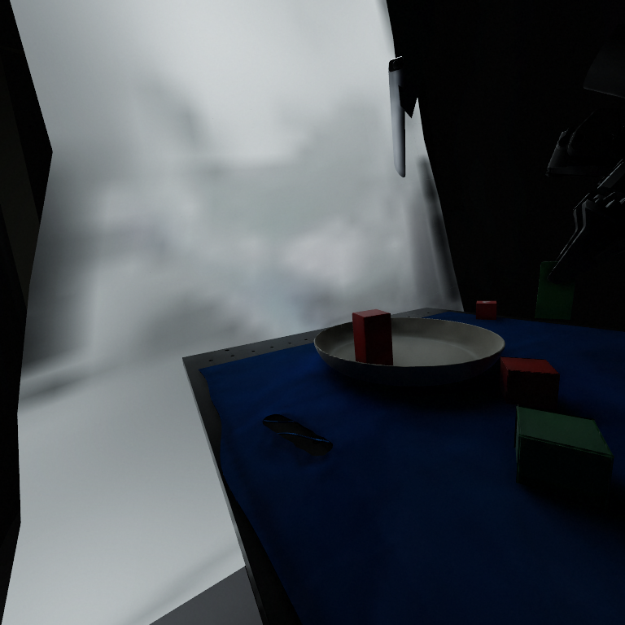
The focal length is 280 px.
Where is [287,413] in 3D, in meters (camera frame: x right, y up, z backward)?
(-0.020, -0.080, -0.217)

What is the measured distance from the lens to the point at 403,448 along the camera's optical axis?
0.168 m

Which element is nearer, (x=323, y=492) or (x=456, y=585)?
(x=456, y=585)

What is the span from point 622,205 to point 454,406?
0.216 metres

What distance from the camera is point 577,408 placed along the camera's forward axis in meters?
0.196

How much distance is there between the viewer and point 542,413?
0.149 metres

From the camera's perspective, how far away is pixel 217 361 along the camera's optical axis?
0.365 meters

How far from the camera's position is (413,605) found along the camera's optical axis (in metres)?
0.092

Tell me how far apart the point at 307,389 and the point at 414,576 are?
0.544ft

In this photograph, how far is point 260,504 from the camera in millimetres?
135

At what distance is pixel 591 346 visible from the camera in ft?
1.025

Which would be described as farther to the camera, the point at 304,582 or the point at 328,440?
the point at 328,440

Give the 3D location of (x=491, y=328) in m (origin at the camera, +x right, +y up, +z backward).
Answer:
(0.270, -0.024, -0.417)

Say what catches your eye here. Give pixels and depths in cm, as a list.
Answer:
- green cube (548,458): 12.8 cm
- plate (422,360): 30.0 cm
- green block (560,307): 28.6 cm
- red cube (541,382): 19.7 cm
- red block (378,352): 27.0 cm

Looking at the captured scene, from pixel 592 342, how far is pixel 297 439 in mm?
370

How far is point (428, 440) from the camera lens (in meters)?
0.173

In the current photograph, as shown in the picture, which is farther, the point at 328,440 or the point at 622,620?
the point at 328,440

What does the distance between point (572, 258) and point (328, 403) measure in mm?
271
